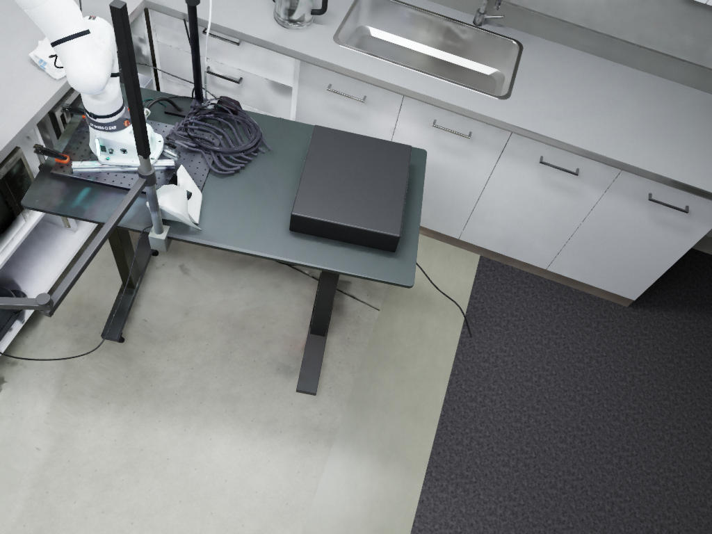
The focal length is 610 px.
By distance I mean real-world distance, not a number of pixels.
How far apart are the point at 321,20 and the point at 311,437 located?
68.70 inches

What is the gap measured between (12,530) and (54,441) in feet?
1.088

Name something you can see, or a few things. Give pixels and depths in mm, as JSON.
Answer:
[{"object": "white curved stand", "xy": [179, 208], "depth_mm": 1771}, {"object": "dark grey box", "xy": [369, 192], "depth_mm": 1915}]

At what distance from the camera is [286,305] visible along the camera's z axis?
9.295ft

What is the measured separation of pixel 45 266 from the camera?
2599 millimetres

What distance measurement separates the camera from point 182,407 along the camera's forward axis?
2.504 meters

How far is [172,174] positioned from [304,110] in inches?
37.82

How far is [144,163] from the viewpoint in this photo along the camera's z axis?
5.104 ft

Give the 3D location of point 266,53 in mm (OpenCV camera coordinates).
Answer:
(-374, -896, 2540)

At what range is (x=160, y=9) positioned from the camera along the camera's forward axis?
2471 mm

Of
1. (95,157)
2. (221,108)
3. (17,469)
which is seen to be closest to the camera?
(95,157)

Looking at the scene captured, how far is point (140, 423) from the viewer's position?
8.014 feet

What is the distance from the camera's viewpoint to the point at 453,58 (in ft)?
9.242

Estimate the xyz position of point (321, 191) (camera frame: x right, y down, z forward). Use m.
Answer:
(-0.107, -0.235, 1.887)

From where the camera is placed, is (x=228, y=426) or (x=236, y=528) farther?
(x=228, y=426)

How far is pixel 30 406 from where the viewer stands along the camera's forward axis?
2416 mm

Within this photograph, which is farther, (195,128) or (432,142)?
(432,142)

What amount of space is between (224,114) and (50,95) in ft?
1.999
